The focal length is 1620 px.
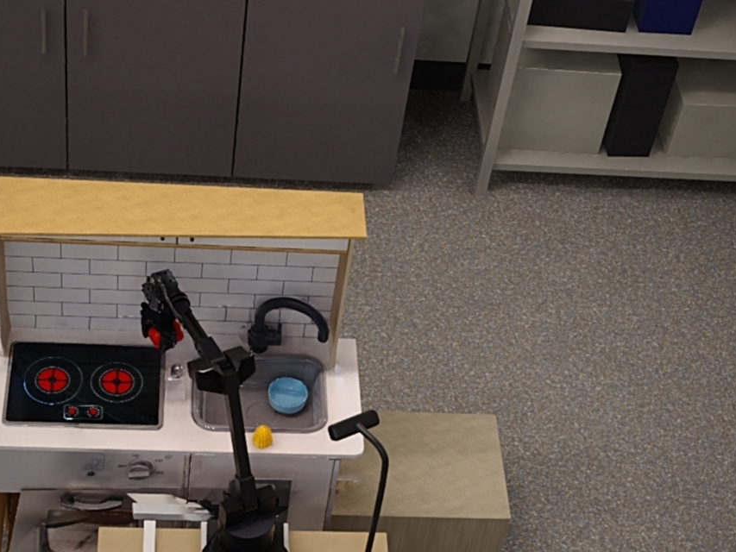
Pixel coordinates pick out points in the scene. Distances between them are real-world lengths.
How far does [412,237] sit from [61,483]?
4.917 feet

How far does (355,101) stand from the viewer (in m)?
4.156

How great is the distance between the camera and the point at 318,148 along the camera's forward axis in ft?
13.995

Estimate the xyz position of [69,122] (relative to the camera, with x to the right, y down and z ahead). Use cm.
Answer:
(-76.5, -39.2, 414.8)

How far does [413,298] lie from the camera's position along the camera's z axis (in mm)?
4154

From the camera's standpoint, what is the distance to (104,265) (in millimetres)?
3080

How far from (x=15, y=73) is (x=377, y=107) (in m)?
0.914

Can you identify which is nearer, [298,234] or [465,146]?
[298,234]

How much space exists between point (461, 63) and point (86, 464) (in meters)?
2.070

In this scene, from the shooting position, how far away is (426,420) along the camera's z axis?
354.3cm

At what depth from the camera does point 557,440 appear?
3888 millimetres

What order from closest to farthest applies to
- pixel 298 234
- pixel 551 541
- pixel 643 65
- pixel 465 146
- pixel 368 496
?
pixel 298 234
pixel 368 496
pixel 551 541
pixel 643 65
pixel 465 146

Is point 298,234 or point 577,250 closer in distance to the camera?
point 298,234

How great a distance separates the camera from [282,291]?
3163 mm

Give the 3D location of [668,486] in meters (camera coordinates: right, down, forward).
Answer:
(0.708, 0.498, 3.831)

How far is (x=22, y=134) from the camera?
416.5 centimetres

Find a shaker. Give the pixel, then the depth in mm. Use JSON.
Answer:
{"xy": [176, 378], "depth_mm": 3068}

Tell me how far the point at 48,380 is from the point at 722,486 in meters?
1.661

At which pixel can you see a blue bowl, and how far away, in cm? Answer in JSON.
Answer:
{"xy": [293, 400], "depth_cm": 322.4}
